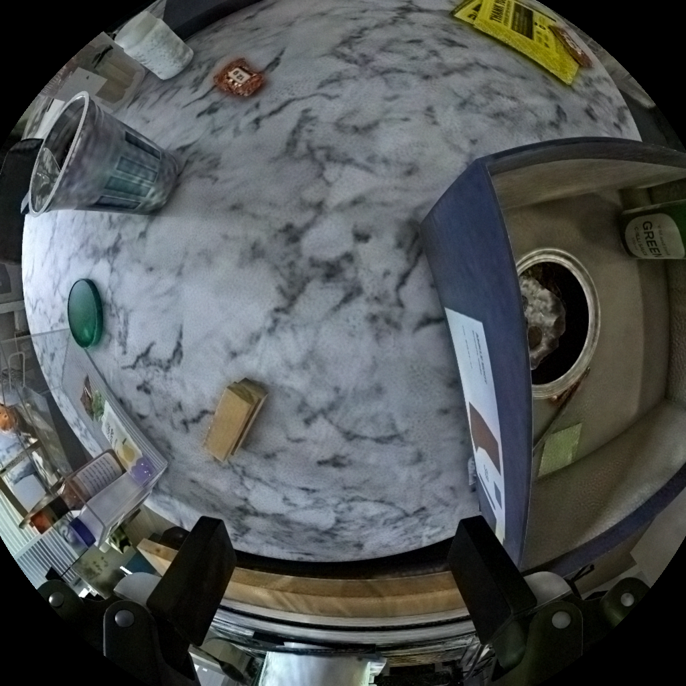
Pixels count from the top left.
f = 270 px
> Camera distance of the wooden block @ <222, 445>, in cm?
20.5 cm.
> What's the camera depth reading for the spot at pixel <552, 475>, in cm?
20.0 cm.
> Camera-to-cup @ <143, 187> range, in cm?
15.6 cm.
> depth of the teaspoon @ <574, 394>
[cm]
17.9 cm.
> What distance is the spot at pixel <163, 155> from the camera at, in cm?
16.2 cm.
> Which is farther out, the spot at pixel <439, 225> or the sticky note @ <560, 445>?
The sticky note @ <560, 445>.
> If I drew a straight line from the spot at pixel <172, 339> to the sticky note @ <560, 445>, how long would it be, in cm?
39.3 cm.
